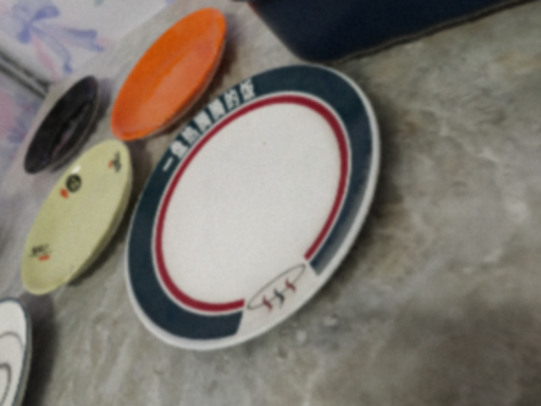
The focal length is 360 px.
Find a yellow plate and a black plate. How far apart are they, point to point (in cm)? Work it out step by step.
Yellow plate: pixel (58, 255), depth ≈ 33.9 cm
Black plate: pixel (65, 115), depth ≈ 52.0 cm
Gap in the image plane ≈ 20.7 cm
Depth gap = 52.0 - 33.9 = 18.1 cm
Straight-line distance = sqrt(gap in the image plane^2 + depth gap^2) = sqrt(20.7^2 + 18.1^2) = 27.5 cm
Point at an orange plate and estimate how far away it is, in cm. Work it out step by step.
Location: (158, 101)
Edge pixels: (117, 138), (223, 15)
Apparent size = sqrt((223 - 117)^2 + (138 - 15)^2) = 162 px
Actual size ≈ 14.7 cm
Depth = focal length * actual size / apparent size = 360 * 14.7 / 162 = 32.7 cm
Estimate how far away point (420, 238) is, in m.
0.154
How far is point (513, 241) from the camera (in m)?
0.134
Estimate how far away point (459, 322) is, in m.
0.132
